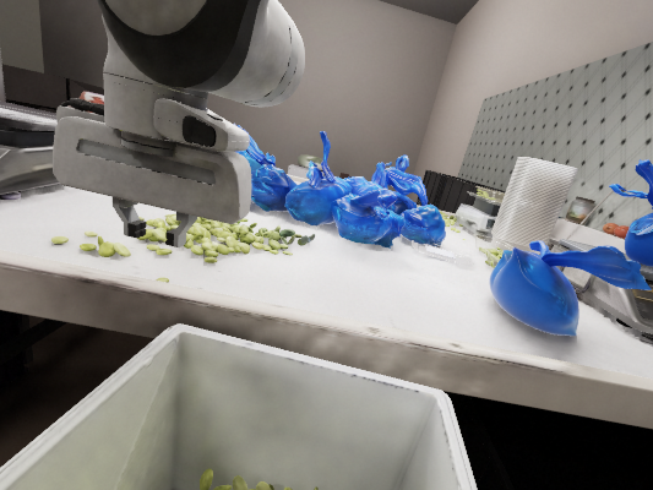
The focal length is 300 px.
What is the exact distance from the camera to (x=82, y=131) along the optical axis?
1.070 ft

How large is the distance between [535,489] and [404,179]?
110.1cm

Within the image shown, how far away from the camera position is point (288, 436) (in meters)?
0.351

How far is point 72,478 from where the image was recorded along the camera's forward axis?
232 millimetres

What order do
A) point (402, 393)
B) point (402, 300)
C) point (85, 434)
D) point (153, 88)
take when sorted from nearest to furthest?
1. point (85, 434)
2. point (153, 88)
3. point (402, 393)
4. point (402, 300)

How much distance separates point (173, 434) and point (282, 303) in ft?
0.633

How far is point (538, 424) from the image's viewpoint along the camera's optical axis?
84.4 centimetres

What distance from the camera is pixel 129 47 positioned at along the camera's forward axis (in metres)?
0.196

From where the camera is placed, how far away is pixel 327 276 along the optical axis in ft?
1.733

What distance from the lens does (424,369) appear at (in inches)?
14.13

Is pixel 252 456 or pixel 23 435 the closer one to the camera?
pixel 252 456

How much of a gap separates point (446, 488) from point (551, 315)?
335 millimetres

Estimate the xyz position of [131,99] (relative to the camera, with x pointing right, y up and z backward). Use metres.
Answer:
(-0.171, 0.129, -0.285)

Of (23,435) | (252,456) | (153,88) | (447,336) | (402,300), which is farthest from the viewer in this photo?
(23,435)

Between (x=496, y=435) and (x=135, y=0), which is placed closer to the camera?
(x=135, y=0)

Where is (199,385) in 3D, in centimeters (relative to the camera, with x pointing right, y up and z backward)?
(-13.9, -15.7, -35.0)

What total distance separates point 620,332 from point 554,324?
0.809 feet

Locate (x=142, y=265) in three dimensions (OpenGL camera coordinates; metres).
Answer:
(-0.252, -0.029, -0.444)

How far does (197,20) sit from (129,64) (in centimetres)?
14.2

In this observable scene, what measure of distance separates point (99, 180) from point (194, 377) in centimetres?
23.5

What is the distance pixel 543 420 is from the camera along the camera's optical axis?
33.02 inches

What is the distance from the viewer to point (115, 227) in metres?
0.549

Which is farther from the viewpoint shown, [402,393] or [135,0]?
[402,393]
